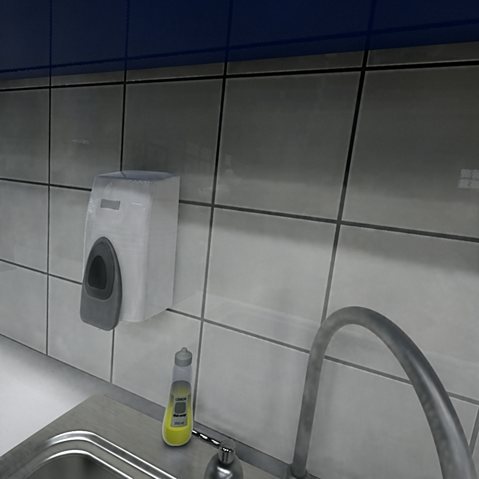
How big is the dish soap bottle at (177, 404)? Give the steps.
Actual size ≈ 13.3 cm
Edge pixels: (177, 365), (177, 445)
Size in pixels = 445 − 365 = 80 px
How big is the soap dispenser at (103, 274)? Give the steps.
Actual size ≈ 14.3 cm
Edge pixels: (99, 329), (106, 237)
Size in pixels = √((106 − 99)² + (329 − 237)²) = 92 px
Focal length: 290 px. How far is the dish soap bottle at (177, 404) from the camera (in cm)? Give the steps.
Depth = focal length × actual size ÷ size in pixels = 290 × 13.3 ÷ 80 = 48.2 cm
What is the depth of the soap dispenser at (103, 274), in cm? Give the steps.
Depth = focal length × actual size ÷ size in pixels = 290 × 14.3 ÷ 92 = 45.1 cm
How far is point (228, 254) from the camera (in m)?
0.477
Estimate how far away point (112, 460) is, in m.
0.451
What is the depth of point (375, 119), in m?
0.374
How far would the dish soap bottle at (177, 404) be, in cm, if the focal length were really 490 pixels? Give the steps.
Depth = focal length × actual size ÷ size in pixels = 490 × 13.3 ÷ 80 = 81.5 cm
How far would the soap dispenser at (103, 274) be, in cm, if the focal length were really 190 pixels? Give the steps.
Depth = focal length × actual size ÷ size in pixels = 190 × 14.3 ÷ 92 = 29.5 cm
